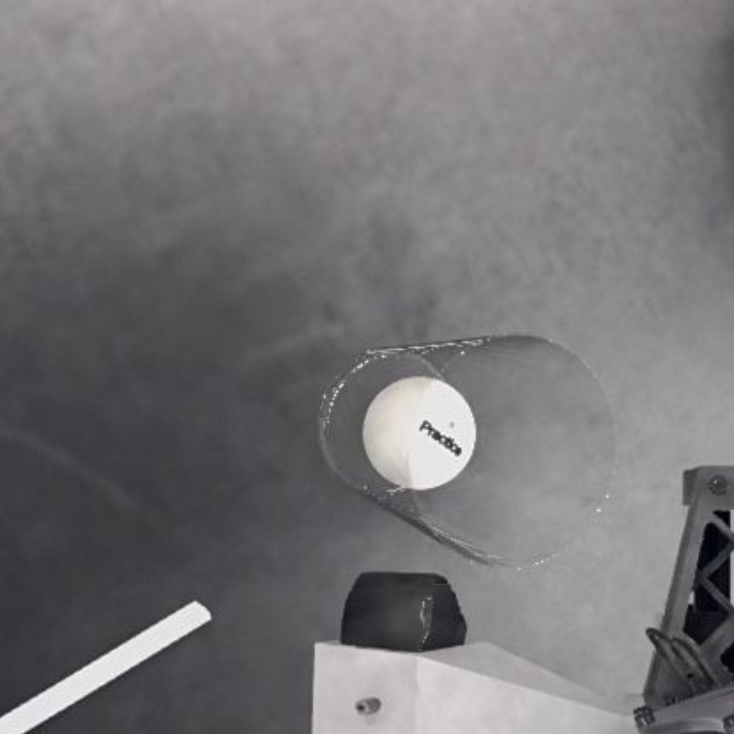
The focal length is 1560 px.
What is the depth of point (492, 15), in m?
0.576
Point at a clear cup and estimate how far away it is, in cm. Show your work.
Position in the image: (497, 512)
Edge pixels: (416, 528), (533, 334)
Apparent span = √((533 - 416)² + (528 - 334)²) = 227 px
Actual span ≈ 7.1 cm
Distance = focal length × actual span / apparent span = 1560 × 7.1 / 227 = 48.8 cm
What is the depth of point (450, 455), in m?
0.538
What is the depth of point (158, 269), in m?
0.533
